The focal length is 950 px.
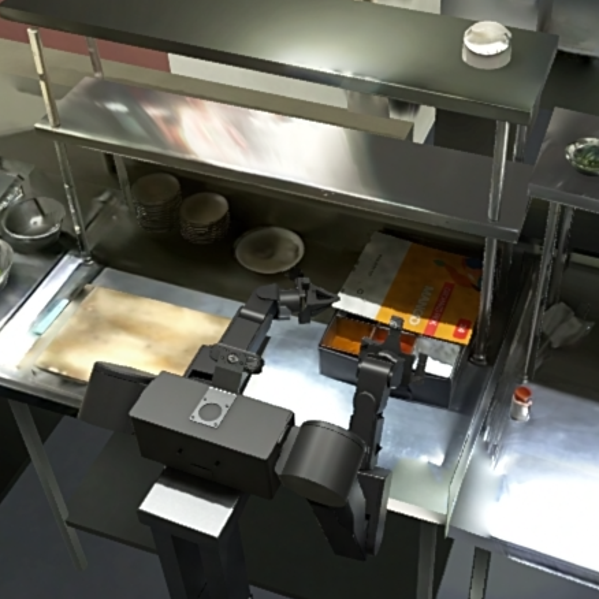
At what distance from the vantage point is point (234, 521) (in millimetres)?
1651

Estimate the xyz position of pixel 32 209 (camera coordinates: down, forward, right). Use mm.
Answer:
(-254, 2735, -755)

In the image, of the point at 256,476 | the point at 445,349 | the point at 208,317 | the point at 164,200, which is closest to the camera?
the point at 256,476

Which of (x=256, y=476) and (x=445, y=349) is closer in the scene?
(x=256, y=476)

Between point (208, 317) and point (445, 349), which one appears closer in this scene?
point (445, 349)

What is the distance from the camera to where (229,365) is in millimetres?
1663

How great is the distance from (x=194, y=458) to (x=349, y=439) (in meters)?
0.272

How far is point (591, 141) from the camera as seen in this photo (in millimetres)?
1913

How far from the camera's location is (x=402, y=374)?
1973 millimetres

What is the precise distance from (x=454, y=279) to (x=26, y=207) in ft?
4.044

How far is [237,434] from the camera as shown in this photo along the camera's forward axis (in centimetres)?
160.1

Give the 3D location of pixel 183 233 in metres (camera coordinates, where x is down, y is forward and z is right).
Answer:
(-0.183, 2.644, -0.318)

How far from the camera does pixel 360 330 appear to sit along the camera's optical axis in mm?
2280

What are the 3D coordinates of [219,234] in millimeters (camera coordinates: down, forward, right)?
(-179, 2632, -219)

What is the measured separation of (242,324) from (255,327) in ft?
0.096

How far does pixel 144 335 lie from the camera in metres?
2.359

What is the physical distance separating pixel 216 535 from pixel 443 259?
106.2 centimetres

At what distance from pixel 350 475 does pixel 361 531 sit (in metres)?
0.294

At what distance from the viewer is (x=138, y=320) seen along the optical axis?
2.397 meters

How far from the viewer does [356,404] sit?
74.03 inches

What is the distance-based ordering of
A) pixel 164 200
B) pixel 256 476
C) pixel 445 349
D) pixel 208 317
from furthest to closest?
pixel 164 200
pixel 208 317
pixel 445 349
pixel 256 476

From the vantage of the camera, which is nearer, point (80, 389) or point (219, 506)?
point (219, 506)

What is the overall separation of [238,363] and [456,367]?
0.668 metres
